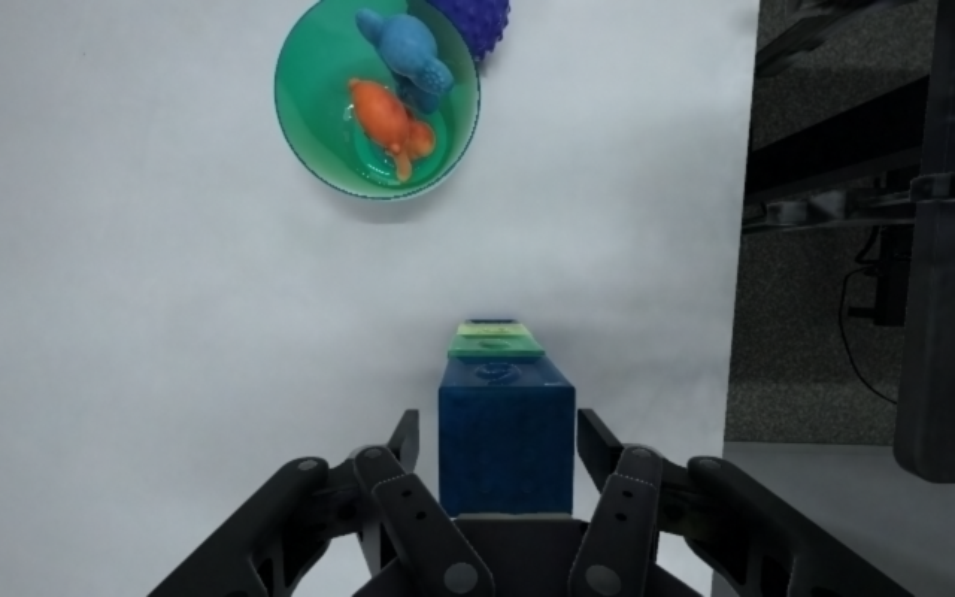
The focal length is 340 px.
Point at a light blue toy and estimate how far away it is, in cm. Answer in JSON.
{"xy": [409, 55], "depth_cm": 23.8}
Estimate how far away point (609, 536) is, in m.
0.07
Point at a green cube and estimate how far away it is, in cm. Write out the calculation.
Position in the image: (479, 345)
Edges: (449, 346), (538, 343)
Size in the image = √((538 - 449)² + (346 - 343)²) = 89 px
Actual size ≈ 5.4 cm
Distance = focal length × actual size / size in the image = 340 × 5.4 / 89 = 20.6 cm
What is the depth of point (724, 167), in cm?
34.0
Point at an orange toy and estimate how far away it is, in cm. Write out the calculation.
Position in the image: (381, 118)
Edges: (360, 80), (418, 158)
Size in the image = √((418 - 360)² + (158 - 80)²) = 97 px
Actual size ≈ 7.9 cm
Distance = focal length × actual size / size in the image = 340 × 7.9 / 97 = 27.7 cm
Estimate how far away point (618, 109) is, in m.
0.34
